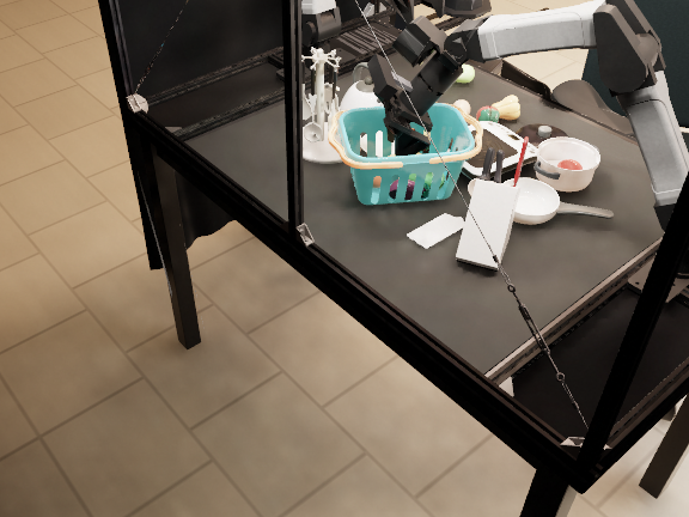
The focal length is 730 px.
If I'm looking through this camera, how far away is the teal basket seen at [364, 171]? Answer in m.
About 1.31 meters
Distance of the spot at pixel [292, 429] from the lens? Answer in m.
About 1.91 meters
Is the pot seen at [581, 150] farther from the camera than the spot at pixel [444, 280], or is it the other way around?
The pot seen at [581, 150]
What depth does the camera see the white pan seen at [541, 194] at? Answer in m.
About 1.41 meters
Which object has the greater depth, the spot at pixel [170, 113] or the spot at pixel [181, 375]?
The spot at pixel [181, 375]
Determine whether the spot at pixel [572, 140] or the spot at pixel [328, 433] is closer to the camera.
The spot at pixel [572, 140]
